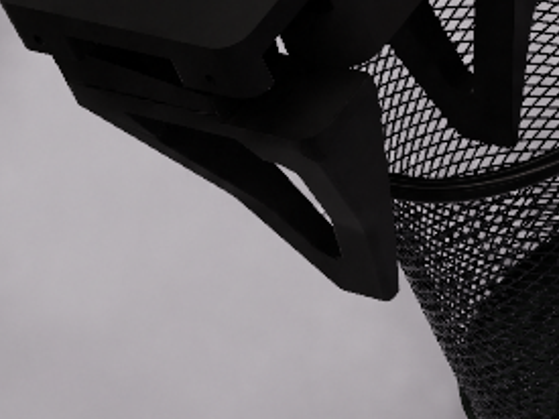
How far off is pixel 57,49 from whoever took this picture? Answer in mm. Number only.
773
Distance of pixel 57,49 relative to pixel 456,64? Answer in mm. Number only.
106
What's the distance between pixel 214,13 and pixel 98,169? Answer in mm. Number only.
303
Say which is nearer to the lens: pixel 456,64 or pixel 98,169.
pixel 456,64
Depth estimate for pixel 78,39, please. Answer in mm. Number only.
770
Please identify which of pixel 429,295 and pixel 214,13 is nearest the camera.
pixel 214,13
Pixel 173,167 is how far from pixel 429,295? Answer in mm. Number only.
172
